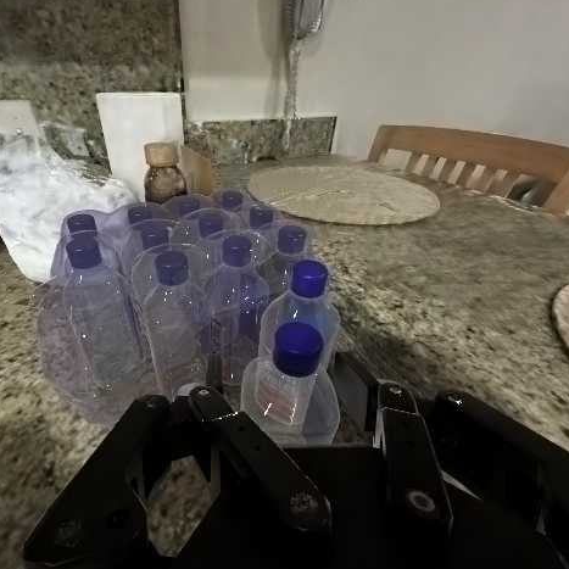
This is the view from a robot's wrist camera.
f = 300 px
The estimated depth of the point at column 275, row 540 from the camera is 0.062 m.
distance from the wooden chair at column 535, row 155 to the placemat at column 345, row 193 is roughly 0.394 m
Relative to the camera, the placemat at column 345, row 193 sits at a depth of 0.619 m.
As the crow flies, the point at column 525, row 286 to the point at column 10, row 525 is 0.558 m.
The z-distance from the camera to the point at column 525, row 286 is 0.396 m.
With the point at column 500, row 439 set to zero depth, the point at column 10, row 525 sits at 0.094 m.
